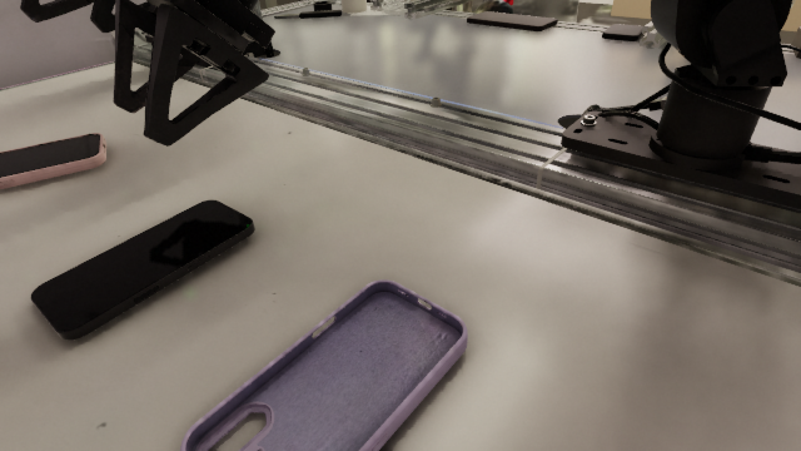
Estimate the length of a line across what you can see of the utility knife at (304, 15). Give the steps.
Real size: about 15.6 cm
Opposite edges: (274, 17), (341, 13)
Apparent size = sqrt((341 - 274)^2 + (17 - 13)^2) = 67 px
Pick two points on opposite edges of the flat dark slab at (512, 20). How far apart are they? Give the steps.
Real size: about 17.4 cm
Opposite edges: (468, 16), (554, 25)
Apparent size = sqrt((554 - 468)^2 + (25 - 16)^2) = 86 px
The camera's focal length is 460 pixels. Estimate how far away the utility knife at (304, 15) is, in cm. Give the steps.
Depth = focal length * real size / apparent size = 460 * 15.6 / 67 = 107.1 cm
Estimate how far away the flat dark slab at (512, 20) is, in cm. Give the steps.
Depth = focal length * real size / apparent size = 460 * 17.4 / 86 = 93.1 cm
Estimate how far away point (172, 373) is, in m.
0.267
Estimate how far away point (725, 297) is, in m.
0.294
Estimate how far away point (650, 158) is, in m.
0.361
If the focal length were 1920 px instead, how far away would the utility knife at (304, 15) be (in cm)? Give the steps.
Depth = focal length * real size / apparent size = 1920 * 15.6 / 67 = 447.0 cm
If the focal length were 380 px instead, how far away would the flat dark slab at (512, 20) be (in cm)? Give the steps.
Depth = focal length * real size / apparent size = 380 * 17.4 / 86 = 76.9 cm
